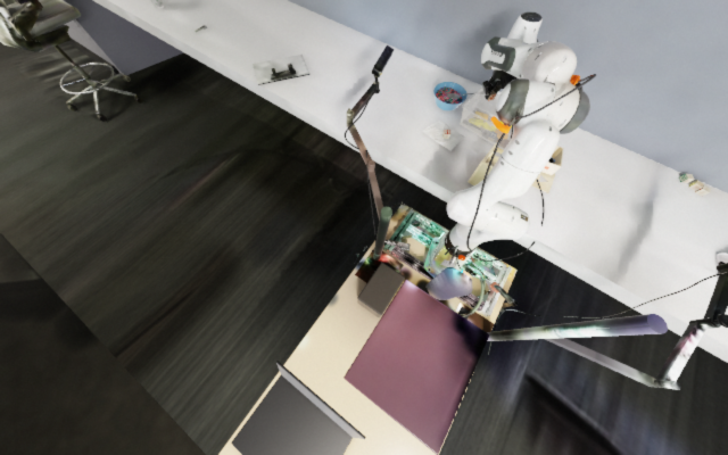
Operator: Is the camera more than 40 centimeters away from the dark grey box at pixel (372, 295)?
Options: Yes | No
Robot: Yes
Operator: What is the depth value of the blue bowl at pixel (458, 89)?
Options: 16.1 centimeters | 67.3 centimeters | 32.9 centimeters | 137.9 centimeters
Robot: 137.9 centimeters
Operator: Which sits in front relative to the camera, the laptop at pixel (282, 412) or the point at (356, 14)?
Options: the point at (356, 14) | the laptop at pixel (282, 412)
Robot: the laptop at pixel (282, 412)
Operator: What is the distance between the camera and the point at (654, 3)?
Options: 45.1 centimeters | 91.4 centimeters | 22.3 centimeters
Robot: 91.4 centimeters
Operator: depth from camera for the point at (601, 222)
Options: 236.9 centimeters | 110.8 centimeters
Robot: 110.8 centimeters
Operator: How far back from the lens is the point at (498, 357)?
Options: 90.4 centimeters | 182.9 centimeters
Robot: 182.9 centimeters
